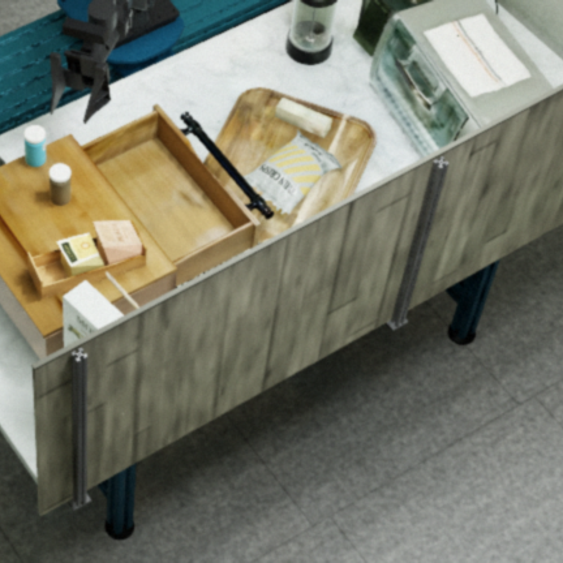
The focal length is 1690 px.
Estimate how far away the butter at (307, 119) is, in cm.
361.3
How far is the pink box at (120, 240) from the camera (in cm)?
325.9
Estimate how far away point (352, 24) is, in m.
3.819
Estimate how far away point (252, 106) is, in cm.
366.5
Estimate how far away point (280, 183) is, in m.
3.516
